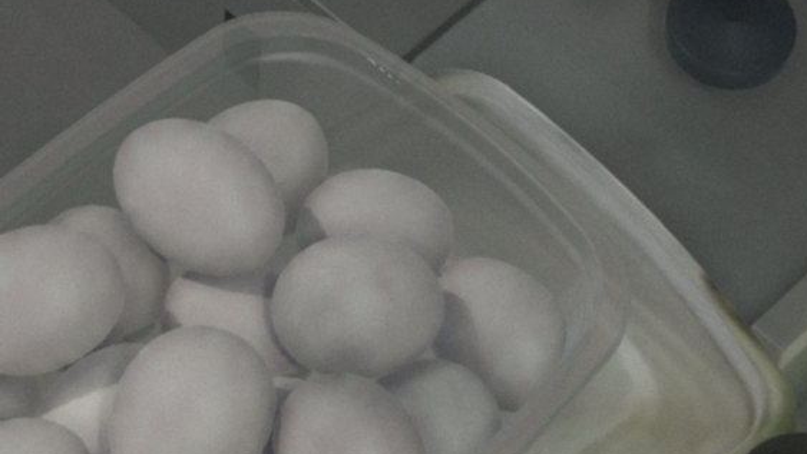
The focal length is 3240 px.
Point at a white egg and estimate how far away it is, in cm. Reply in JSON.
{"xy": [211, 215], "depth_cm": 95.6}
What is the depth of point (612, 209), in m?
1.065
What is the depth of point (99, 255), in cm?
94.0
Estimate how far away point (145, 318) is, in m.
0.981
